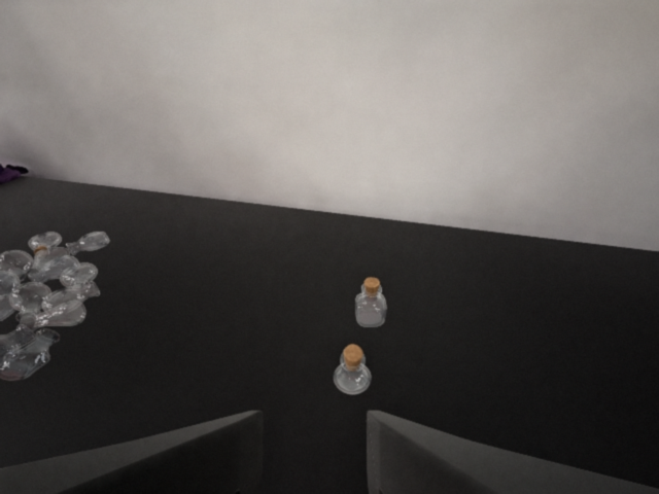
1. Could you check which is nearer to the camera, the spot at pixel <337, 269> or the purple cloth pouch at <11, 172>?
the spot at pixel <337, 269>
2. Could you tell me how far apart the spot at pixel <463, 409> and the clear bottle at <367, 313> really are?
approx. 5.7 cm
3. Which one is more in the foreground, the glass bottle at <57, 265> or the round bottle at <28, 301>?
the round bottle
